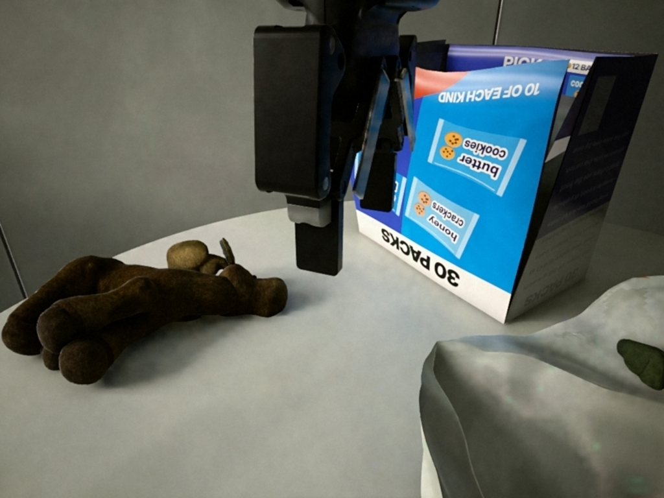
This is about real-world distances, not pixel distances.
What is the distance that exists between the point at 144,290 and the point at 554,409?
0.30 meters

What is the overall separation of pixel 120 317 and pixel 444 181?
1.025ft

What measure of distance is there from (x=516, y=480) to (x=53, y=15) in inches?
33.96

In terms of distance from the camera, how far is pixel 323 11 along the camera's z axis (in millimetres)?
163

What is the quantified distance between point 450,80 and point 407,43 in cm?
14.9

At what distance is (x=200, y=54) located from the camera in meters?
0.74

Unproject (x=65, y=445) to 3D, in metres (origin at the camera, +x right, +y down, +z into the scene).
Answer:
(-0.172, 0.127, 0.271)

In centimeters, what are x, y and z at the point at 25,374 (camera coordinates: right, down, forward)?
(-24.0, 9.8, 32.8)

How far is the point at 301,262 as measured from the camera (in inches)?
7.93

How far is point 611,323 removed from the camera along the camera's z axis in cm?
26.5

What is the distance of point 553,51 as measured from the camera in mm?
454

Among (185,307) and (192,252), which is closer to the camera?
(185,307)

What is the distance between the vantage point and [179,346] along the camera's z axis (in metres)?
0.36

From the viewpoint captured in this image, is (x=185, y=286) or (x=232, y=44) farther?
(x=232, y=44)

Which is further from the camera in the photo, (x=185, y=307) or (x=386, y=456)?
(x=185, y=307)

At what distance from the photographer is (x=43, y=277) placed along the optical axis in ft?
2.77

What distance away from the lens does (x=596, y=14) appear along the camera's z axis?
891 millimetres

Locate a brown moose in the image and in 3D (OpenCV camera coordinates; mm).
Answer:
(137,304), at (-159, 45, 341)
